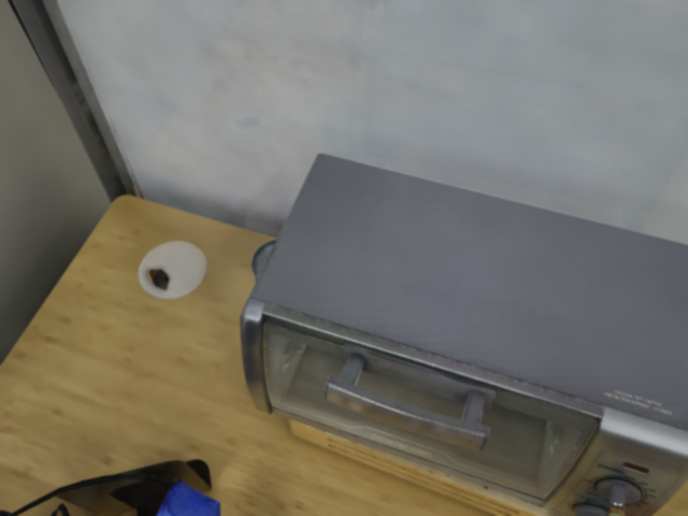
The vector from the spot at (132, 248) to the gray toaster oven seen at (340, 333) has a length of 45.4 cm.
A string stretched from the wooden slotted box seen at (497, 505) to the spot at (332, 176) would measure 37.9 cm.
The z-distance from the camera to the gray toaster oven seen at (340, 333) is 53.1 cm.
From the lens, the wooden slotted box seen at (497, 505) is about 64.7 cm away.
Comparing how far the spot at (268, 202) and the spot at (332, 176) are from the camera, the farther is the spot at (268, 202).
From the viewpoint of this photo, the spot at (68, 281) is 84.4 cm away.
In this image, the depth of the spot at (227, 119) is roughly 77.8 cm.
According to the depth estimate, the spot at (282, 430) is 73.3 cm from the camera.
